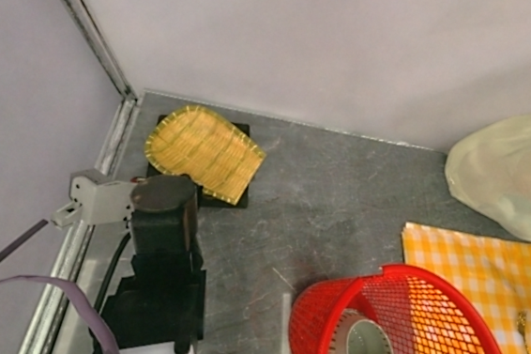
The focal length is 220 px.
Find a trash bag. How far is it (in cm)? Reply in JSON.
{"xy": [494, 172], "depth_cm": 53.4}
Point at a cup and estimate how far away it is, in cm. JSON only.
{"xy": [357, 347], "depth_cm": 39.6}
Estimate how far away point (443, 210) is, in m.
0.604
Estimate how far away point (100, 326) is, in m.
0.148
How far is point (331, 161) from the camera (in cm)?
57.8
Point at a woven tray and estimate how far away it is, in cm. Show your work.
Position in the image: (227, 151)
Edge pixels: (159, 123), (249, 180)
Span in the image = √((249 − 159)² + (180 − 123)²) = 107 px
Real span ≈ 20.9 cm
Distance from the camera = focal length × real span / span in the image = 220 × 20.9 / 107 = 43.0 cm
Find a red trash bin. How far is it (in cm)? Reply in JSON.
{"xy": [318, 307], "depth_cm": 30.8}
